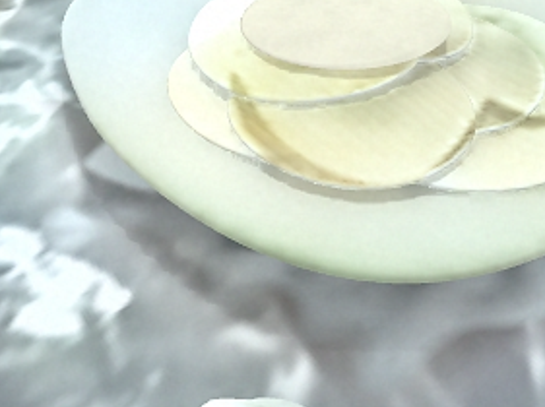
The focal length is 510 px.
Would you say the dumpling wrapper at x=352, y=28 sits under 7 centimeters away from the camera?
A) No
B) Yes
A) No
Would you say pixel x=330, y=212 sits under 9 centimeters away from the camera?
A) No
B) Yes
A) No
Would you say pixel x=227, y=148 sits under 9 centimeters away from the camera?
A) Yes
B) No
B) No
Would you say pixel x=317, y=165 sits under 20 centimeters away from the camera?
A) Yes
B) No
A) Yes
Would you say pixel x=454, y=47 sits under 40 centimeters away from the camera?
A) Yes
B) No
A) Yes
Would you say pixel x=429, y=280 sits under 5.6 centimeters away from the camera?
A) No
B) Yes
A) No
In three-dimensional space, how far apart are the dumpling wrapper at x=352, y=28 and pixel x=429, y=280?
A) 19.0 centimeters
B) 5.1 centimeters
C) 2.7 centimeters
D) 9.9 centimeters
D) 9.9 centimeters
